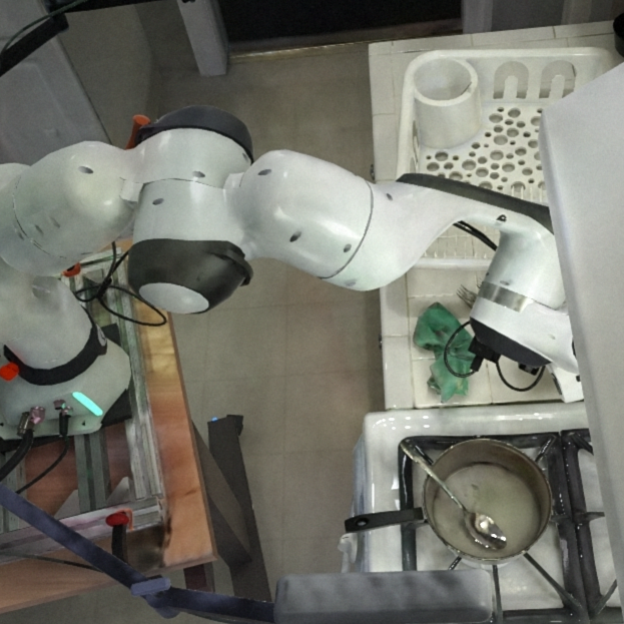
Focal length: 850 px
Which one is closer up, the stove grate at (x=569, y=557) or the white dish rack at (x=443, y=74)?
The stove grate at (x=569, y=557) and the white dish rack at (x=443, y=74) differ in depth, and the closer of them is the stove grate.
With the spot at (x=487, y=366) as zero, what's the depth of the spot at (x=444, y=25) in feet?
The offset in depth of the spot at (x=444, y=25) relative to the spot at (x=487, y=366) is 5.6ft.
When you look at this photo, can you tell me which of the two, the spot at (x=262, y=96) or the spot at (x=159, y=322), is positioned farther away from the camera that took it?
Of the spot at (x=262, y=96) and the spot at (x=159, y=322), the one with the larger depth is the spot at (x=262, y=96).
How far from the camera would you say the spot at (x=19, y=278) is in feet?
The spot at (x=19, y=278) appears at a camera distance of 3.4ft.
